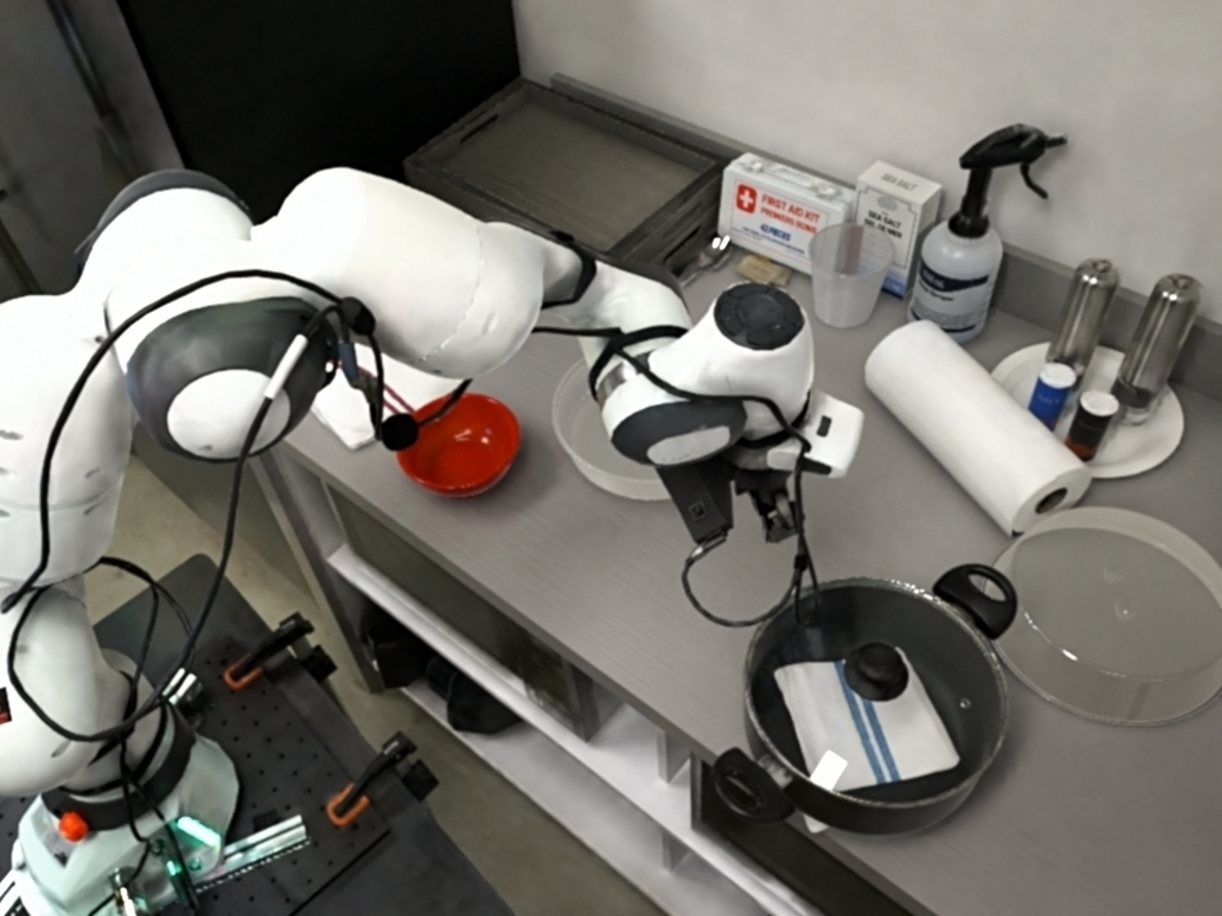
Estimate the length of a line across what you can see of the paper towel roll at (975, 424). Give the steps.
Real span: about 11.5 cm
Opposite edges: (939, 460), (1009, 391)
Apparent span = sqrt((1009 - 939)^2 + (460 - 391)^2) = 98 px
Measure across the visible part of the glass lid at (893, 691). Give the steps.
Real span: about 24.5 cm
Opposite edges: (744, 691), (1007, 691)
Apparent span = 1007 - 744 = 263 px
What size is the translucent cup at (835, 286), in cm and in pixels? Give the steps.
Real span: about 14.3 cm
Opposite edges: (821, 321), (862, 224)
Apparent span = sqrt((862 - 821)^2 + (321 - 224)^2) = 105 px
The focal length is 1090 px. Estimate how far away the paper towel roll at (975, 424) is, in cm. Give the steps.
Distance from the camera = focal length * real span / apparent span = 1090 * 11.5 / 98 = 127.9 cm
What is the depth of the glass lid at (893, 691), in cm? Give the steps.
Distance from the camera = focal length * real span / apparent span = 1090 * 24.5 / 263 = 101.5 cm
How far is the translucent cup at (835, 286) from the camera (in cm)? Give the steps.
Distance from the camera = focal length * real span / apparent span = 1090 * 14.3 / 105 = 148.4 cm
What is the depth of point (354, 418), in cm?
153.9
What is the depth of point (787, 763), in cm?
102.2
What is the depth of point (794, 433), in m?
0.908
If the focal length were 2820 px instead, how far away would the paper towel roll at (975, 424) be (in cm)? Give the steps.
Distance from the camera = focal length * real span / apparent span = 2820 * 11.5 / 98 = 330.9 cm
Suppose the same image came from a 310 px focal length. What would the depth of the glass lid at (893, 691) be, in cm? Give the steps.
Distance from the camera = focal length * real span / apparent span = 310 * 24.5 / 263 = 28.9 cm
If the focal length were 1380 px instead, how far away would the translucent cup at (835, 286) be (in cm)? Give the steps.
Distance from the camera = focal length * real span / apparent span = 1380 * 14.3 / 105 = 187.9 cm
